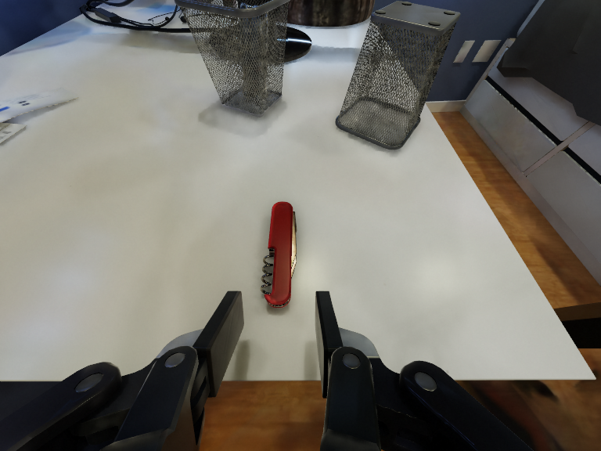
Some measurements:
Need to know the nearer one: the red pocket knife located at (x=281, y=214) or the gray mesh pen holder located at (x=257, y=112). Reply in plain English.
It's the red pocket knife.
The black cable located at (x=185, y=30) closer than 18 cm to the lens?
no
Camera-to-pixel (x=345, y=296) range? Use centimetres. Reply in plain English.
The depth is 15.8 cm.
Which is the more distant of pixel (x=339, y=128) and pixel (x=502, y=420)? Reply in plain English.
Pixel (x=502, y=420) sits farther back.
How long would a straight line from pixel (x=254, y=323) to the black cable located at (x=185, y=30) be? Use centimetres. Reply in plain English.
Somewhere around 57.8 cm.
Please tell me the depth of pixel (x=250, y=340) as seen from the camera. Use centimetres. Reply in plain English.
I'd say 14.0 cm.
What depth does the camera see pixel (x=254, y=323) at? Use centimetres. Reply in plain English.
Depth: 14.6 cm.
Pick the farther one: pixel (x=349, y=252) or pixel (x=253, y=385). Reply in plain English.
Pixel (x=253, y=385) is deeper.
